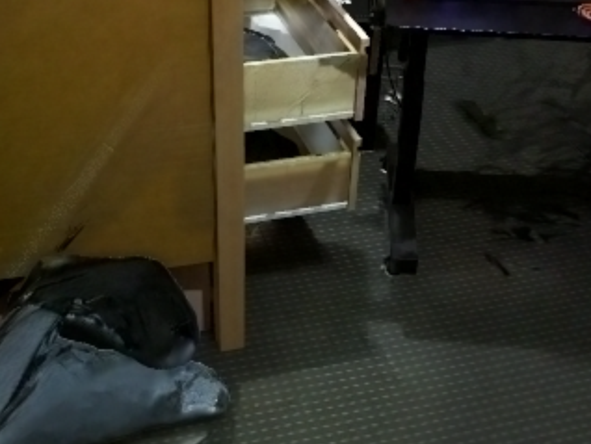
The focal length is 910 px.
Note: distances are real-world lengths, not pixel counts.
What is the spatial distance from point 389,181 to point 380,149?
1.014 ft

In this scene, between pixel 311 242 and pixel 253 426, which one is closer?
pixel 253 426

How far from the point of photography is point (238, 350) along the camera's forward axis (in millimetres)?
2241

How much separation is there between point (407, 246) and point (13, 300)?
41.63 inches

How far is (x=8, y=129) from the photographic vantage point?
1767 millimetres

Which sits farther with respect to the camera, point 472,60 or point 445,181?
point 472,60

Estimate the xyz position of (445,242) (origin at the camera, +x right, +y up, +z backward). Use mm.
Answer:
(434, -60, -2634)

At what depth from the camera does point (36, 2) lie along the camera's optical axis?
164.4 cm

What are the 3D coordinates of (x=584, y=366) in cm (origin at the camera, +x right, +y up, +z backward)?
(71.6, -35.9, -223.5)

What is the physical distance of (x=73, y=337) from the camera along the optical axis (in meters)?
1.957

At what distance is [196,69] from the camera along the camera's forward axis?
1806 mm

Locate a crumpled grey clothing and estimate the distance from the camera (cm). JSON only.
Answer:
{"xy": [45, 404], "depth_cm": 180.9}

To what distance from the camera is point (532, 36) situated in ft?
6.666

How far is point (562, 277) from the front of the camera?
2520mm

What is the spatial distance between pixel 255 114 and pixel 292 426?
707 mm

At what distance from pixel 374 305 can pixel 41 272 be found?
88.2 centimetres

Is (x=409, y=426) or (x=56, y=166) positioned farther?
(x=409, y=426)

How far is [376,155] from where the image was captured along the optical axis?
3.013 metres
